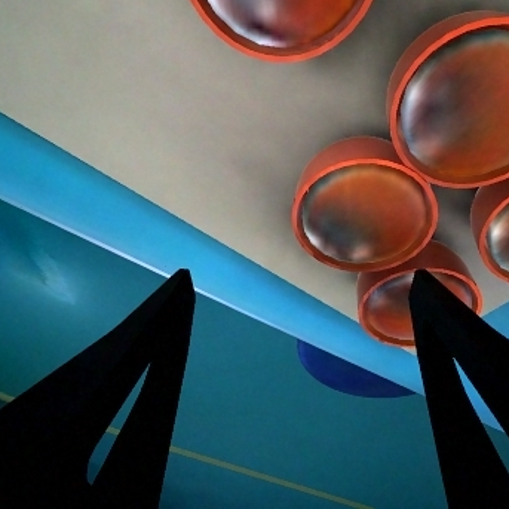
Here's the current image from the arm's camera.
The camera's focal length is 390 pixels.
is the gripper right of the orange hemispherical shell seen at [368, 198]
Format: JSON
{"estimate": false}
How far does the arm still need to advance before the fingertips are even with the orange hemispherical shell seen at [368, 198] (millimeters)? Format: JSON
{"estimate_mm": 32}
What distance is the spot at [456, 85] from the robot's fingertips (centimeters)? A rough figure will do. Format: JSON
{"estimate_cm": 8}
